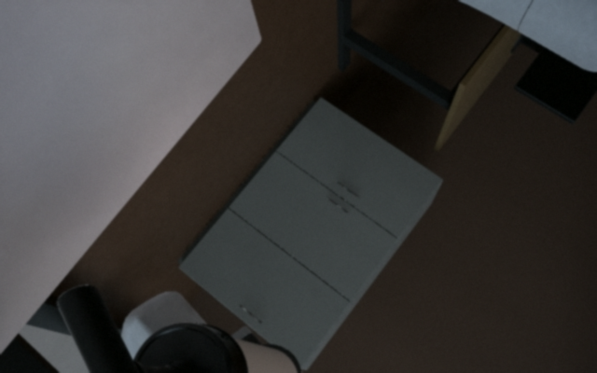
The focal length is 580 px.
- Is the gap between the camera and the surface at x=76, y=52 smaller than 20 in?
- Yes
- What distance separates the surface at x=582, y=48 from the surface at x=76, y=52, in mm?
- 424 mm
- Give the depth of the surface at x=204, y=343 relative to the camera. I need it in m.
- 0.196 m
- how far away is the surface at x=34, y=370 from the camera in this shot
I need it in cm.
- 133.4 cm
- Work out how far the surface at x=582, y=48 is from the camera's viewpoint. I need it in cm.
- 52.0 cm
